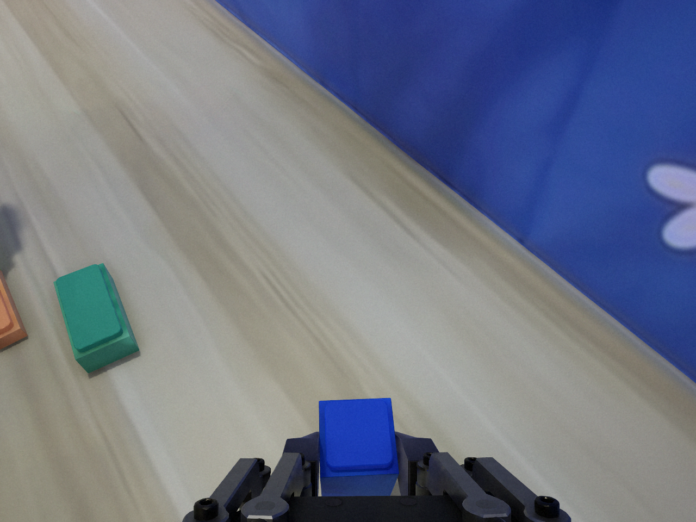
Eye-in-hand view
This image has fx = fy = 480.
The distance from the camera to the dark green flat brick near (95, 329) is 29 cm.
Of pixel (524, 507) and pixel (91, 330), the shallower in depth is pixel (524, 507).
The distance between the lens and pixel (102, 315) is 29 cm.
Relative to the camera, pixel (63, 277) sits at a depth of 31 cm.
Comparing pixel (329, 426) and pixel (508, 493), the smaller distance from the camera belongs to pixel (508, 493).
Between pixel (329, 426) and the dark green flat brick near (95, 329), the distance is 17 cm.
Straight-line distance, pixel (508, 493) to pixel (63, 277): 29 cm.
The camera is separated from pixel (294, 518) by 12 cm.
